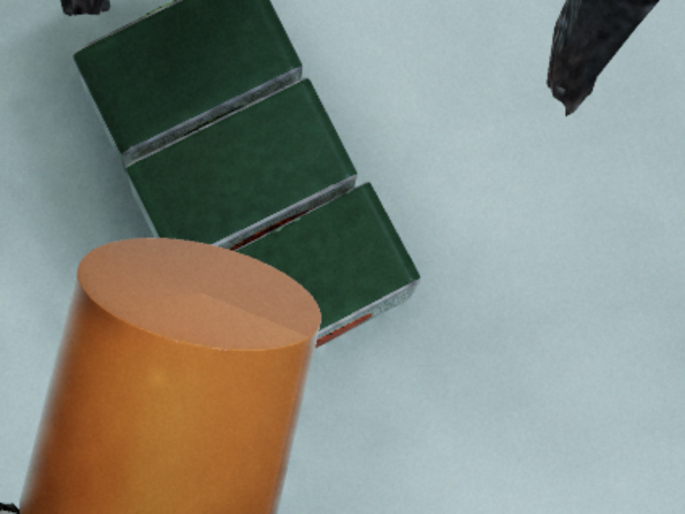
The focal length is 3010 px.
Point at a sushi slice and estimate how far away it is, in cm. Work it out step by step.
Pixel: (288, 133)
Edges: (147, 223), (335, 129)
Size in pixels = sqrt((335 - 147)**2 + (223 - 129)**2) = 210 px
True size ~ 3.8 cm
Depth = focal length * true size / size in pixels = 3010 * 3.8 / 210 = 54.5 cm
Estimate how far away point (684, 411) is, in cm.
58.4
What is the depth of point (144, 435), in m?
0.429
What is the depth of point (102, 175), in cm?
58.3
